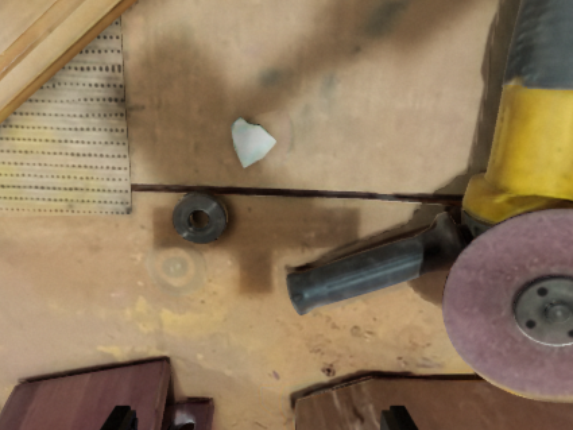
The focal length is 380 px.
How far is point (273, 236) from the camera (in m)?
0.30
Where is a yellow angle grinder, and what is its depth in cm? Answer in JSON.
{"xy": [534, 246], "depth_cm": 20.5}
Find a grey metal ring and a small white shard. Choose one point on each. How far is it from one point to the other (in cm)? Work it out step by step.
Grey metal ring: at (216, 216), depth: about 28.5 cm
Small white shard: at (258, 140), depth: about 26.9 cm
Difference in the image plane: about 6.2 cm
Depth difference = 28.5 - 26.9 = 1.6 cm
Total distance = sqrt(difference in the image plane^2 + depth difference^2) = sqrt(6.2^2 + 1.6^2) = 6.4 cm
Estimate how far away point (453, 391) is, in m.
0.33
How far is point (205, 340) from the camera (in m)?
0.33
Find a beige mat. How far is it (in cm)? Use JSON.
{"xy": [74, 146], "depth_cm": 27.4}
